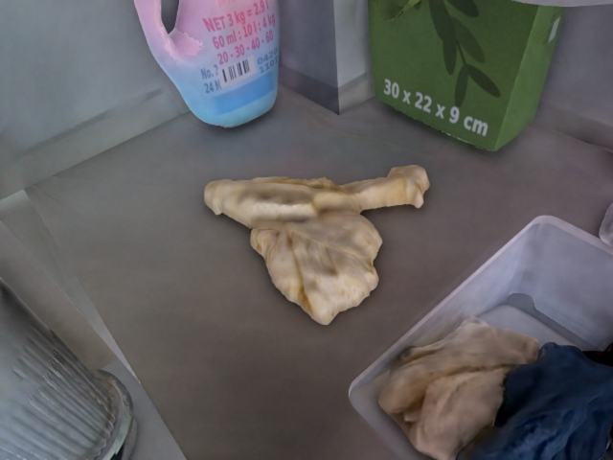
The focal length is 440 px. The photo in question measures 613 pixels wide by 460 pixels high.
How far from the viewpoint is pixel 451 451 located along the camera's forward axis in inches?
13.90

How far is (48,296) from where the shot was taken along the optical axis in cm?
111.3

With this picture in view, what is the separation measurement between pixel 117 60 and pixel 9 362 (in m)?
0.574

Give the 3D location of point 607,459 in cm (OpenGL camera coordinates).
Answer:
(31.0, -23.6, -45.2)

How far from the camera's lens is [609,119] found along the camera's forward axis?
538mm

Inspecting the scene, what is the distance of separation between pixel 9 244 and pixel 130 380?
56.3cm

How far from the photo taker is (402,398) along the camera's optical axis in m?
0.384

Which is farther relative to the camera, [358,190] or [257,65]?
[257,65]

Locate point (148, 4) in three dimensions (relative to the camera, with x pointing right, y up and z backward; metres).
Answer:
(-0.188, 0.269, -0.523)

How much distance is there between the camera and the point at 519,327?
54.4cm

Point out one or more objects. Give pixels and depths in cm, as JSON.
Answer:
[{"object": "pale yellow garment", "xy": [310, 262], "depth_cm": 44.2}, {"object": "beige cloth", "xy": [434, 385], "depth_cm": 37.3}, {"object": "detergent bottle", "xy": [210, 72], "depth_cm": 59.2}]

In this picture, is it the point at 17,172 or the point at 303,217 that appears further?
the point at 17,172

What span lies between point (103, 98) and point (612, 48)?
65.4 centimetres

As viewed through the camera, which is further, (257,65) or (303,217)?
(257,65)

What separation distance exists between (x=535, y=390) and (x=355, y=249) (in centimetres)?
20.3

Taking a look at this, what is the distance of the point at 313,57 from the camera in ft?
2.143

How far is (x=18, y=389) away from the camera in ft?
2.696

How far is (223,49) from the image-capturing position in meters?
0.584
